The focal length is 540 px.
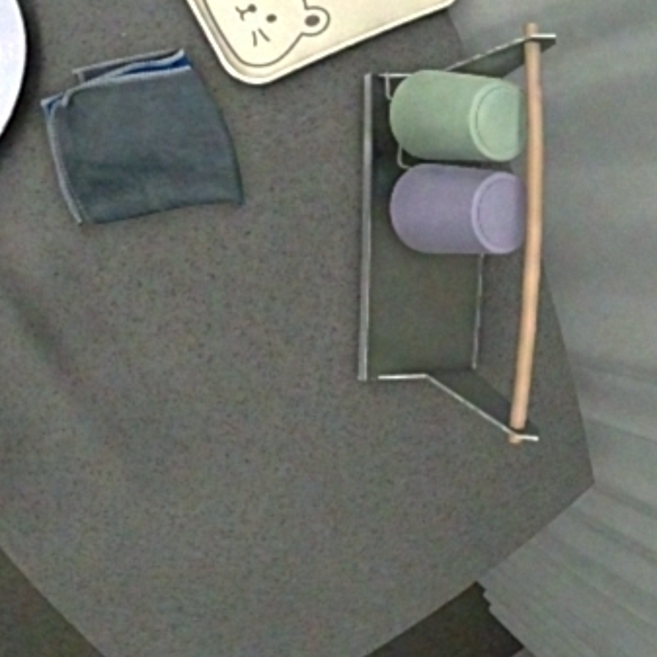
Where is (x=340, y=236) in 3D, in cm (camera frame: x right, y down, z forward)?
(1.1, -8.5, 49.3)

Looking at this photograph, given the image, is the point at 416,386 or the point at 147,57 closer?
the point at 147,57

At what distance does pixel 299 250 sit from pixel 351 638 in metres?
0.485

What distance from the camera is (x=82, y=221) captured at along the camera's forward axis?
396 millimetres

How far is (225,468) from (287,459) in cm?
6.3

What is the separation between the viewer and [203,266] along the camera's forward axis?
1.488 feet

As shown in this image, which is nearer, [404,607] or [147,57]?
[147,57]

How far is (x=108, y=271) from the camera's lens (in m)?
0.425

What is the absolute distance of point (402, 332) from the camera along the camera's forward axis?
0.521 m

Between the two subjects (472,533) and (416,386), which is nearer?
(416,386)

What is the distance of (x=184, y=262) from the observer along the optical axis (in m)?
0.447

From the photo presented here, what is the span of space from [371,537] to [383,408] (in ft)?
0.518

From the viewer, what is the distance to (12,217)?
0.386m

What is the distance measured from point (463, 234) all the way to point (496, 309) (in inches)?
7.79

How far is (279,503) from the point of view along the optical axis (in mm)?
527

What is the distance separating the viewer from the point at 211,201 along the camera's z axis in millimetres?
440

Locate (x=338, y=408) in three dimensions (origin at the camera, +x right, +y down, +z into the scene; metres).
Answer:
(0.010, 0.079, 0.528)

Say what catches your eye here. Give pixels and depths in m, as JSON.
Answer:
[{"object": "purple cup", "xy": [472, 227], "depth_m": 0.385}, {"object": "cup rack", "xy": [400, 287], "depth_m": 0.510}, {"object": "light green cup", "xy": [472, 131], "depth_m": 0.364}]
